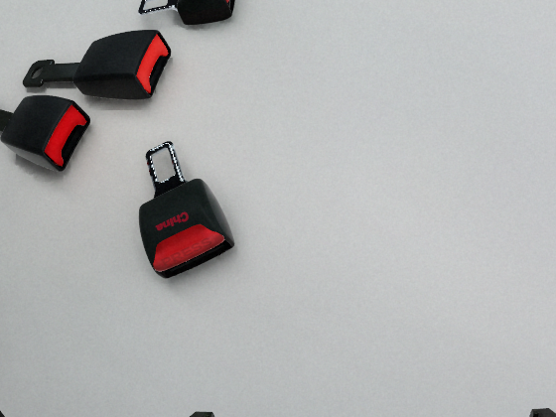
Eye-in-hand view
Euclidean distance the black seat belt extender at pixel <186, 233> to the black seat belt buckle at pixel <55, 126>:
14.7 cm
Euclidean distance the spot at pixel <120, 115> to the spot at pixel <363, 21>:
20.5 cm
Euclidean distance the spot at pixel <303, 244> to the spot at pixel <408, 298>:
7.0 cm
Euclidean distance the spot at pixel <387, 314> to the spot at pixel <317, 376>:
5.3 cm
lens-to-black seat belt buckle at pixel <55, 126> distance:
32.1 cm
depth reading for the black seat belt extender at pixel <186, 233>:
26.6 cm
